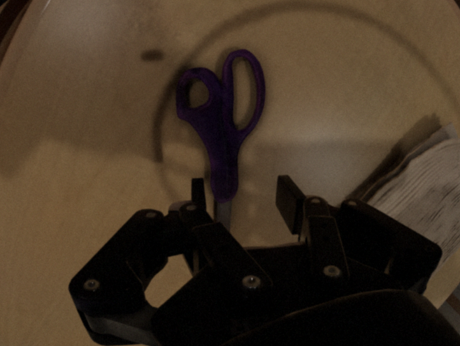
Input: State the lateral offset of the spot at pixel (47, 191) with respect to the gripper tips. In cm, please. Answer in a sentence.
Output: To be in line with the spot at pixel (47, 191), the fingertips should slide 16.3 cm to the left.
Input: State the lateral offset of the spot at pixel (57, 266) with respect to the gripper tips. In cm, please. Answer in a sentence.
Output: To be in line with the spot at pixel (57, 266), the fingertips should slide 17.5 cm to the left.
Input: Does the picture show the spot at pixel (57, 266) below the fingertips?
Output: Yep.
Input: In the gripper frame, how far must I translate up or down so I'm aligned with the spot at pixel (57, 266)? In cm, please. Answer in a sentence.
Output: The up/down offset of the spot at pixel (57, 266) from the tool axis, in the gripper's own frame, is 10.9 cm down.
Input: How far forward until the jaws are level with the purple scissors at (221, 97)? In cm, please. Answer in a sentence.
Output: The fingertips would draw even with the purple scissors at (221, 97) after a forward move of 3.9 cm.
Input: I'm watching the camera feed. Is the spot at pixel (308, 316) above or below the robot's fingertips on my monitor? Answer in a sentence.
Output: The spot at pixel (308, 316) appears below the robot's fingertips in the image.
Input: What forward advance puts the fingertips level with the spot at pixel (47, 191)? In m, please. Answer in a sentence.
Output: The approach-axis offset between the TCP and the spot at pixel (47, 191) is 0.044 m.
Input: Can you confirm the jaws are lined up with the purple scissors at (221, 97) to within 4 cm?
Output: nope
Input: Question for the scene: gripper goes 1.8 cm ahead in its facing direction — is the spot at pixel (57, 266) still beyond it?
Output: yep
